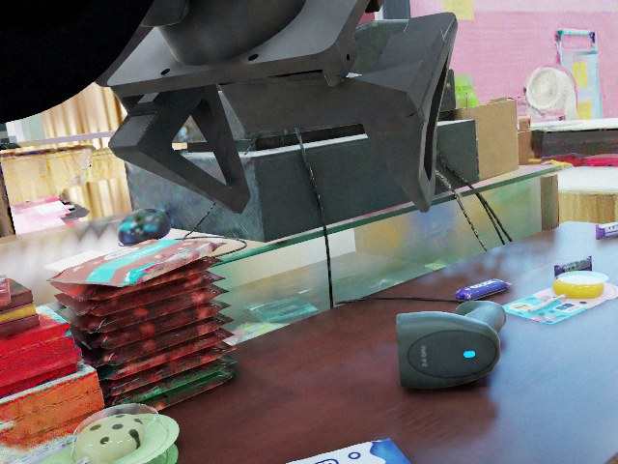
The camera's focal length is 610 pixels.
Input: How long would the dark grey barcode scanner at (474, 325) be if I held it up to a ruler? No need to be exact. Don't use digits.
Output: Nine centimetres.
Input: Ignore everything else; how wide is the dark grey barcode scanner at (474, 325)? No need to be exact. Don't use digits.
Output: Six centimetres.
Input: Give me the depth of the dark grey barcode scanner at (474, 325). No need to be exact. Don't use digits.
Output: Fifty-two centimetres.
